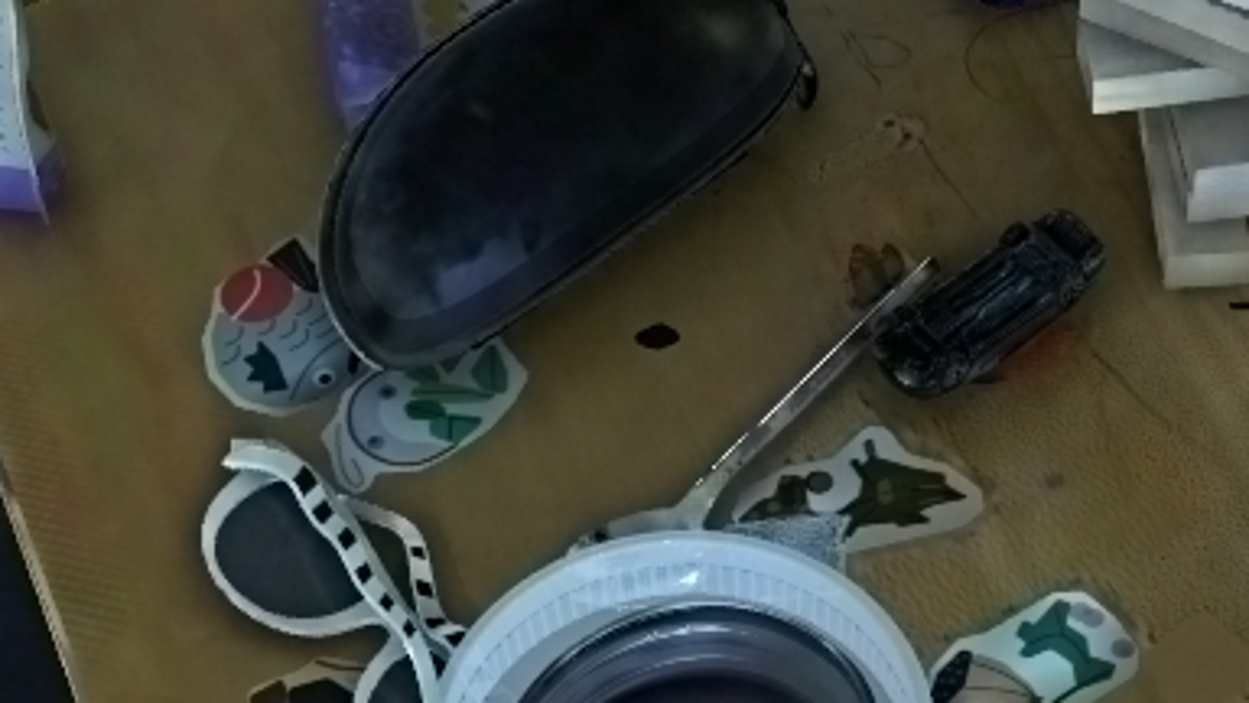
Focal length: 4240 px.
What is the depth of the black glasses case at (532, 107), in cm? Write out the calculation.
True size ≈ 7.9 cm
Opposite edges: (468, 17), (627, 240)
Size in the image = sqrt((627 - 468)^2 + (240 - 17)^2) = 274 px
Distance = focal length * true size / size in the image = 4240 * 7.9 / 274 = 122.2 cm
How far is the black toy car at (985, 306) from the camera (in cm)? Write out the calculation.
True size ≈ 7.5 cm
Opposite edges: (884, 379), (1092, 231)
Size in the image = sqrt((1092 - 884)^2 + (379 - 231)^2) = 255 px
Distance = focal length * true size / size in the image = 4240 * 7.5 / 255 = 124.7 cm
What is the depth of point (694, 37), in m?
1.22
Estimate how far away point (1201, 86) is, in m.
1.20
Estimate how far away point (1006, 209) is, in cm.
124.4
